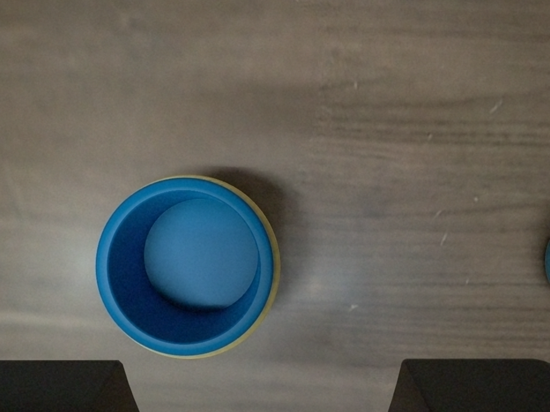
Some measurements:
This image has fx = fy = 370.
Query: So how far away from us is the blue cup at 204,249 in this picture (cm)?
Result: About 21.0 cm.
Query: I want to know how far the point at 368,215 is from the camera. Use cm.
Result: About 22.2 cm.
Query: If I'm looking through this camera, how far away is the point at 215,353 (cm)?
Result: About 17.5 cm.
Query: What's the distance to the point at 484,227 from the camera position (cm)?
Result: About 22.1 cm.
Query: camera to the point at 464,286 distance pls
Use cm.
Result: About 22.1 cm.
